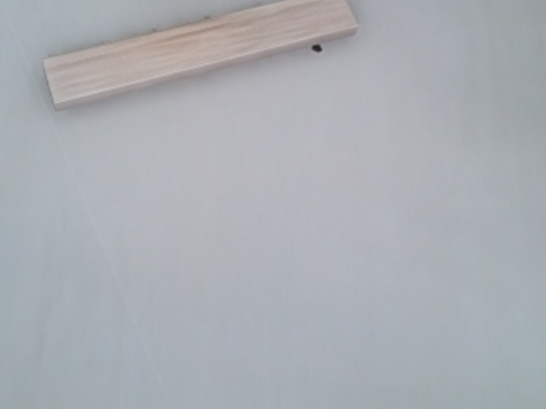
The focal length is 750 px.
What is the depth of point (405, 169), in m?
0.25
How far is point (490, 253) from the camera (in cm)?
23.7
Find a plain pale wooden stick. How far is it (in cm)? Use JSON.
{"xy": [81, 82], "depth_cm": 24.7}
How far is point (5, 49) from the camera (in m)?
0.26
